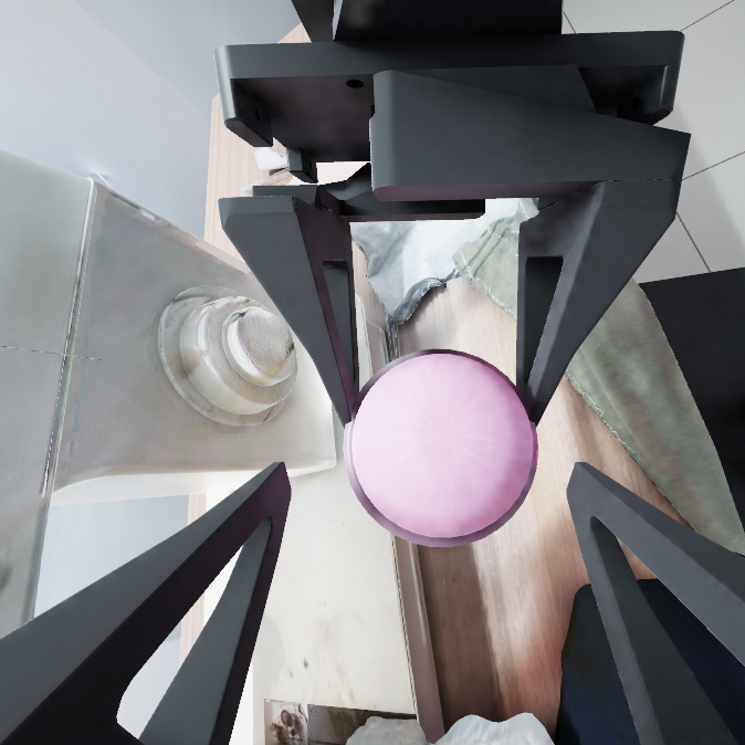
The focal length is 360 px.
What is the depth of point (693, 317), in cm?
64.6
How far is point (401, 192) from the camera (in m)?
0.088
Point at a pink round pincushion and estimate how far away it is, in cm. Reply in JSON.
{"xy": [413, 475], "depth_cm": 9.7}
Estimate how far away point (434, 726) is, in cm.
22.4
